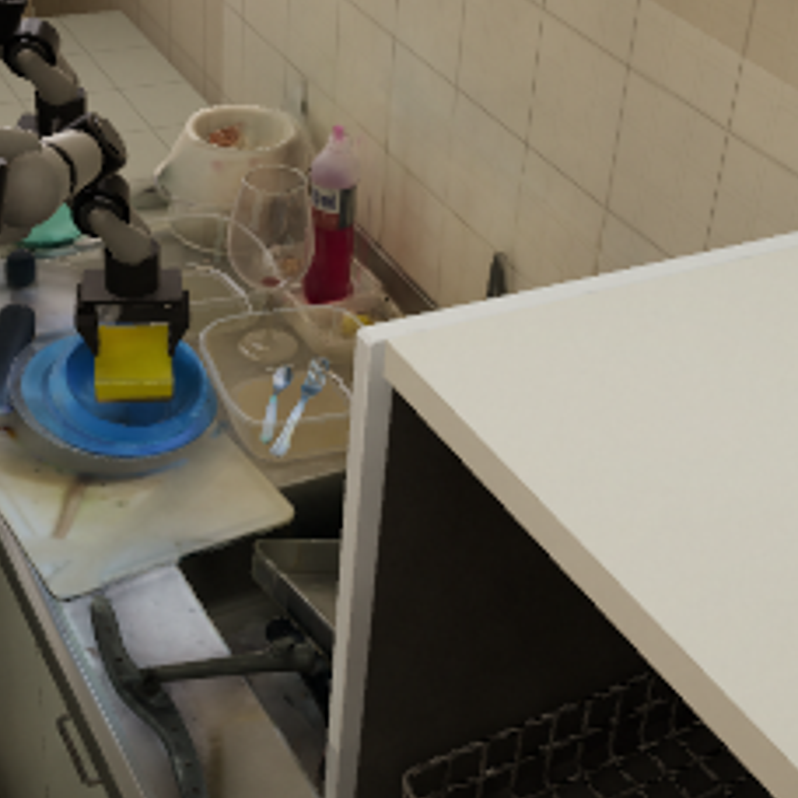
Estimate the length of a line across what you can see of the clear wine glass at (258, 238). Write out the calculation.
Physical span ≈ 10.3 cm
Endpoints: (227, 238), (315, 238)
Span in pixels = 315 - 227 = 88 px
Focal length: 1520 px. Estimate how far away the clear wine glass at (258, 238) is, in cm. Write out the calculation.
Depth = focal length * physical span / span in pixels = 1520 * 10.3 / 88 = 177.9 cm
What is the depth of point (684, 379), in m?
0.859
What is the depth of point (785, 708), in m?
0.642
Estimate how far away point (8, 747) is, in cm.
211.6
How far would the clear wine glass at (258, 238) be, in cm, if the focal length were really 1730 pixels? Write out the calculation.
Depth = focal length * physical span / span in pixels = 1730 * 10.3 / 88 = 202.5 cm
